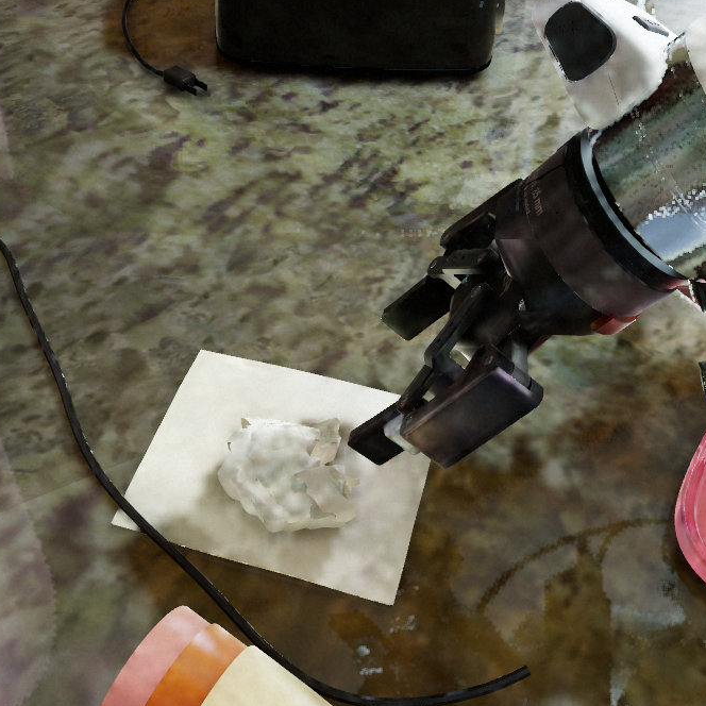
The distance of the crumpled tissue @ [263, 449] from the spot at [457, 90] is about 19 inches.
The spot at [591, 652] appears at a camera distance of 19 inches.
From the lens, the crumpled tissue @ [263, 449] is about 21 inches away.
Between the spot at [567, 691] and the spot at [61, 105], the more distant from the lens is the spot at [61, 105].
